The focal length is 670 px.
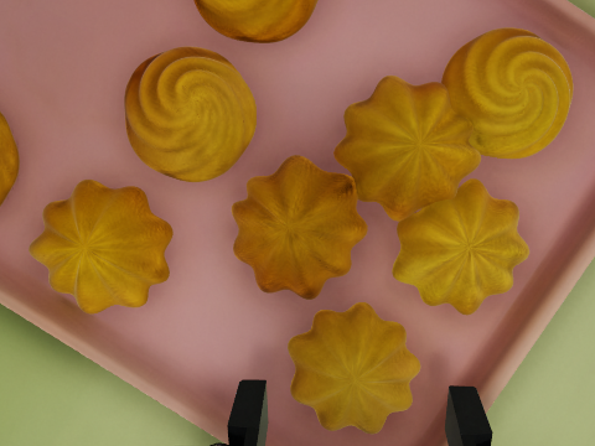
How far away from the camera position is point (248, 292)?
0.22m

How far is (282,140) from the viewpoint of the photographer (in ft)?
0.71

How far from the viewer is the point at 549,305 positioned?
8.11 inches

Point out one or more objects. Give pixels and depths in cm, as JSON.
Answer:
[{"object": "swirl cookie", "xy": [193, 134], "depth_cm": 20.2}, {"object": "brown star cookie", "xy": [314, 217], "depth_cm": 20.2}]

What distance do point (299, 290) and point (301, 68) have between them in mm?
70

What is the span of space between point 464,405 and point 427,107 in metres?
0.09

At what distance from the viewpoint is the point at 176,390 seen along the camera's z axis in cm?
21.6

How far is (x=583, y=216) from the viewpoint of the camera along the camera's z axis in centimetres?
21.2

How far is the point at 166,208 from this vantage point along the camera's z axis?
0.22 metres

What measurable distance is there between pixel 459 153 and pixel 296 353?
3.13 inches

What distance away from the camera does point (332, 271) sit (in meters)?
0.21

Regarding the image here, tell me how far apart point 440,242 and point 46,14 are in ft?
0.47

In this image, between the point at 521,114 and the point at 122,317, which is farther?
the point at 122,317

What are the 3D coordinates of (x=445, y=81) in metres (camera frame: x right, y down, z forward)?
(0.046, -0.044, 0.207)

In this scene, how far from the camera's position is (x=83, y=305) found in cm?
21.2

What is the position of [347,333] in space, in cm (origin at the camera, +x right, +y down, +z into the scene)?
(1.6, 3.5, 20.9)

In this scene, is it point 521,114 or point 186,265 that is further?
point 186,265
